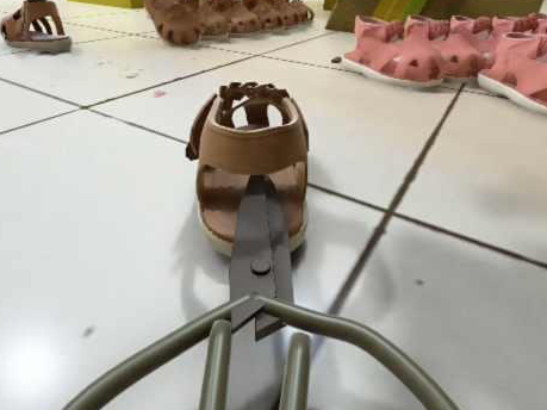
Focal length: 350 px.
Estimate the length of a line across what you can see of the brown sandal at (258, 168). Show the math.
Physical size: about 6.1 cm
Endpoints: (196, 168), (307, 168)
Apparent size = 307 - 196 = 111 px
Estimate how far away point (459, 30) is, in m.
0.502
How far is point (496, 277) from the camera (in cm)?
16.8
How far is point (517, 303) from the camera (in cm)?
15.5
